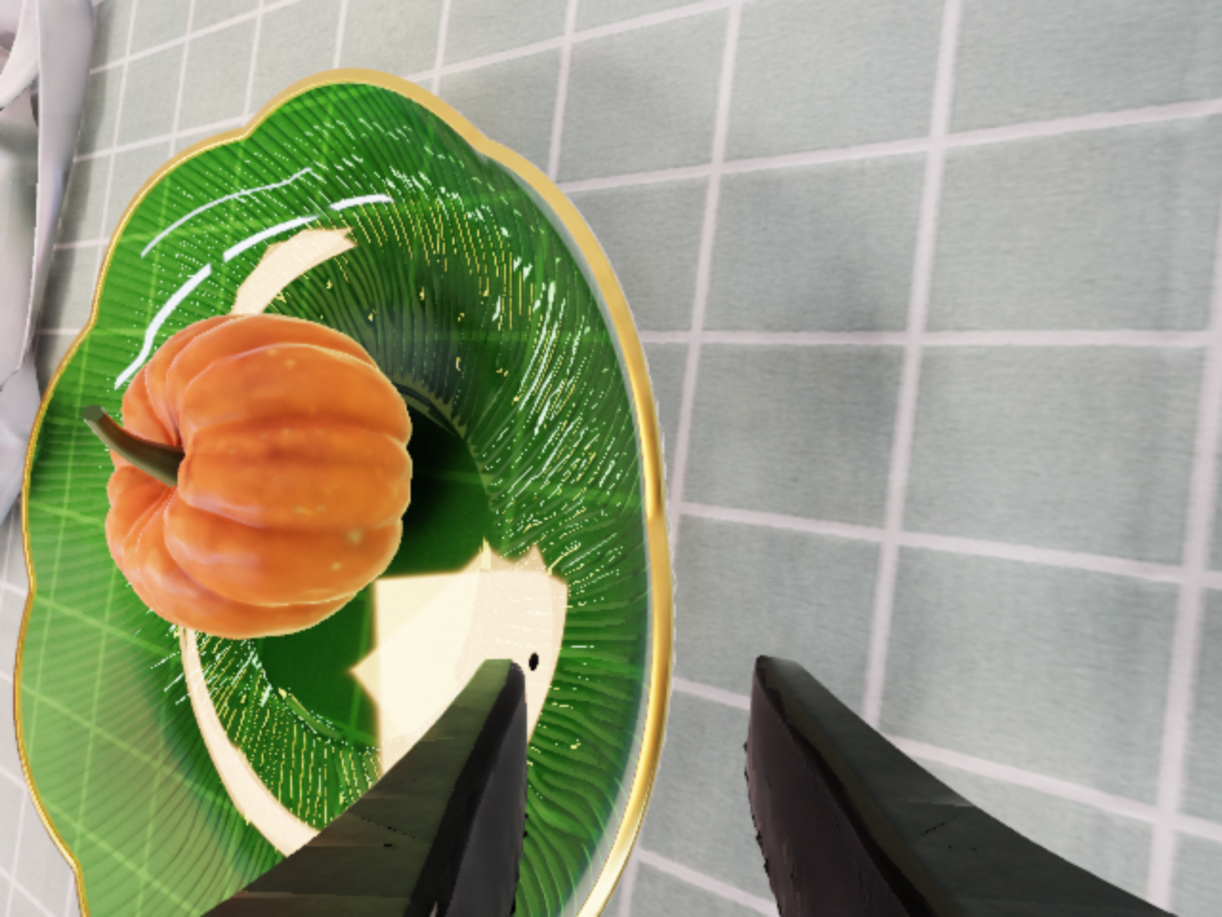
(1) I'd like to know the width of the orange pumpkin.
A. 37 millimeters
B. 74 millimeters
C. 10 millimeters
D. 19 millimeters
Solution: B
